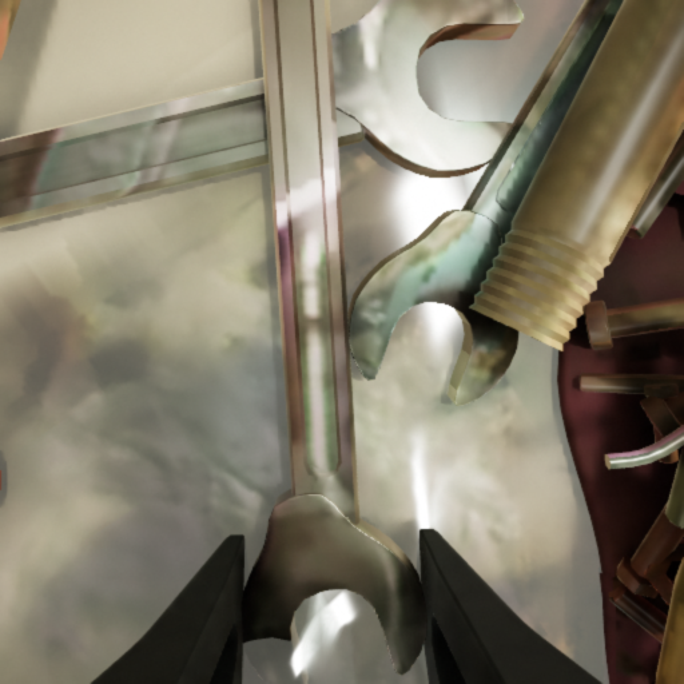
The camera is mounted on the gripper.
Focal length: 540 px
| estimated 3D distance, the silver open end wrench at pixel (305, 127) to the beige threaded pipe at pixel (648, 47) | 5.2 centimeters. |
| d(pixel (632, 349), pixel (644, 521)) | 3.3 centimeters. |
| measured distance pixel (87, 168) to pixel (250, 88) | 3.2 centimeters. |
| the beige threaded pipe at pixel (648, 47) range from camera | 7.6 centimeters. |
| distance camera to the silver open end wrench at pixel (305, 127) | 9.1 centimeters. |
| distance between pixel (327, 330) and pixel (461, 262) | 2.6 centimeters. |
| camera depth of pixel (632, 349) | 9.7 centimeters. |
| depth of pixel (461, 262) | 9.5 centimeters. |
